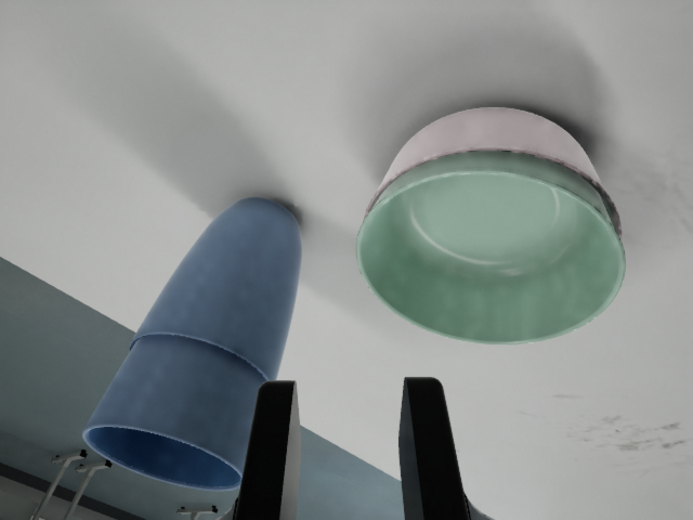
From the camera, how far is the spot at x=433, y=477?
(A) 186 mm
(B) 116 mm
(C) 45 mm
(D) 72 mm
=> D
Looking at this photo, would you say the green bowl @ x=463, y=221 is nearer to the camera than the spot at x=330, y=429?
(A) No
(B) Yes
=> B
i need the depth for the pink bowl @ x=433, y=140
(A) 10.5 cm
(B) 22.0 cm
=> B
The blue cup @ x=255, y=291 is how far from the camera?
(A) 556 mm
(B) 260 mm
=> B
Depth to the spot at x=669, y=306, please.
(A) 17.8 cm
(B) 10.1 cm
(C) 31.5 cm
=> C
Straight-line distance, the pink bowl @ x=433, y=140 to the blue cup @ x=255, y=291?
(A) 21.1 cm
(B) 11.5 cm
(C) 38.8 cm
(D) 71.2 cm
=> B
